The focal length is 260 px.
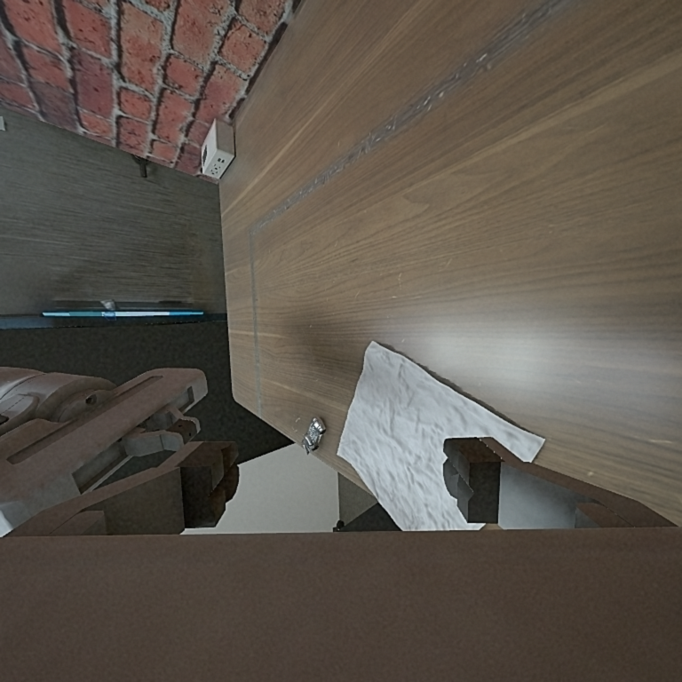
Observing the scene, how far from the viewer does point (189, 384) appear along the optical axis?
0.317 metres

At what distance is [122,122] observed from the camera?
645 mm

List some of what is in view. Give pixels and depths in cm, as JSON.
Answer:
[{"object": "white box", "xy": [223, 138], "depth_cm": 62.6}]

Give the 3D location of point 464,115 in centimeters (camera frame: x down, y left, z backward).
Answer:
(-20.4, -11.2, -23.4)

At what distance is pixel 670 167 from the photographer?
151 mm

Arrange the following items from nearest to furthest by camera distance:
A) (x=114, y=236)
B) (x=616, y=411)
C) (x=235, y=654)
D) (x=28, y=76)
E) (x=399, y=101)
1. (x=235, y=654)
2. (x=616, y=411)
3. (x=399, y=101)
4. (x=28, y=76)
5. (x=114, y=236)

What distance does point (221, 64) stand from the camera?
0.503m

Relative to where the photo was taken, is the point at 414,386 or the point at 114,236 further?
the point at 114,236

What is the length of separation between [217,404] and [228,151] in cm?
159.4

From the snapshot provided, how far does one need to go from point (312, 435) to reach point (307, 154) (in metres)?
0.470

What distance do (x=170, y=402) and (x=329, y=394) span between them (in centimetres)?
22.1

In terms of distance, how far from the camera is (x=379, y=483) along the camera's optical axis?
351mm

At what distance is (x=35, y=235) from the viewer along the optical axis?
4.156 ft

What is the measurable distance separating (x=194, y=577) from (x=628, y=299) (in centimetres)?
25.1

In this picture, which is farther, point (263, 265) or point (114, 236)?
point (114, 236)

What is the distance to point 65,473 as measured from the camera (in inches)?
7.59

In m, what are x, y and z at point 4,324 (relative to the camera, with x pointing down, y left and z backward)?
(-0.076, 1.558, -1.199)

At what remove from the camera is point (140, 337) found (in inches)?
59.41
